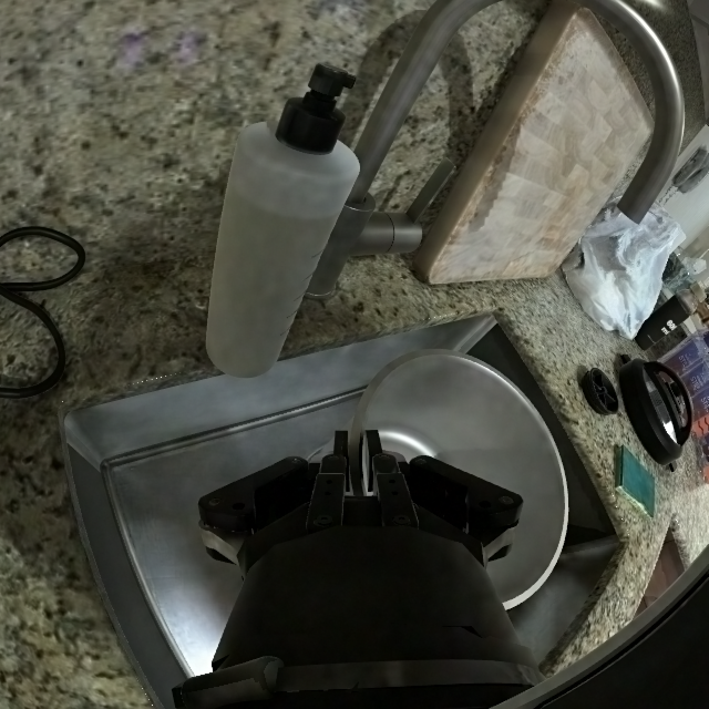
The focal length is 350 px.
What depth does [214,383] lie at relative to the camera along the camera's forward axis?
11.39 inches

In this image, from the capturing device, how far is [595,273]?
58.0 cm

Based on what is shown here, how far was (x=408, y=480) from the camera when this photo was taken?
15.6 cm

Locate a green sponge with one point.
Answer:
(638, 483)

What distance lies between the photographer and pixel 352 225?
0.274 m

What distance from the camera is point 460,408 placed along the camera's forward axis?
31.8 centimetres

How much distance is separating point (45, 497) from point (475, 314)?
499 mm

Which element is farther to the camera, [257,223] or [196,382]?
[196,382]

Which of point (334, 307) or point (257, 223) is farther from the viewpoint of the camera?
point (334, 307)

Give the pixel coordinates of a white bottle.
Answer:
(245, 334)

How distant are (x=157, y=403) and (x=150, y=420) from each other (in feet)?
0.110

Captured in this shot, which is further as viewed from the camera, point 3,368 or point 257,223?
point 3,368

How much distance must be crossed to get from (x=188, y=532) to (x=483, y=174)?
478 mm

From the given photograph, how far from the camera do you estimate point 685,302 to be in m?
0.569

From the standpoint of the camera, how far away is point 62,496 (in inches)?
6.37

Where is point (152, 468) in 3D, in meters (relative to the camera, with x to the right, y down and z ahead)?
(-0.222, 0.124, 0.330)

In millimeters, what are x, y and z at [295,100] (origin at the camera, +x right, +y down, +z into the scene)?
(-26, -112, 126)

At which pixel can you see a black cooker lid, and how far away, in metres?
(663, 439), 0.432 metres

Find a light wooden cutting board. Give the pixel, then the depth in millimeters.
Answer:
(483,226), 373 millimeters

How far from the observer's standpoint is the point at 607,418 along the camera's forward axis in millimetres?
452

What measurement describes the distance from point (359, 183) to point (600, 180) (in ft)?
1.421
